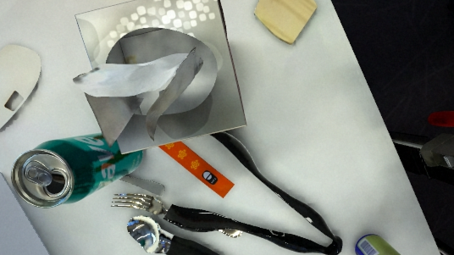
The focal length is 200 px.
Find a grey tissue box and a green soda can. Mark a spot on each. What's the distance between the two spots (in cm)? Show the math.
Grey tissue box: pixel (189, 87), depth ≈ 21.0 cm
Green soda can: pixel (67, 159), depth ≈ 18.2 cm
Difference across the image ≈ 12.4 cm
Depth difference = 21.0 - 18.2 = 2.8 cm
Straight-line distance = √(difference across the image² + depth difference²) = √(12.4² + 2.8²) = 12.7 cm
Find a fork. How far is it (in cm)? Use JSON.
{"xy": [157, 204], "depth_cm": 30.6}
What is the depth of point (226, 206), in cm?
31.2
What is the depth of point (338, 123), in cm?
29.5
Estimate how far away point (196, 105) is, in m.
0.213
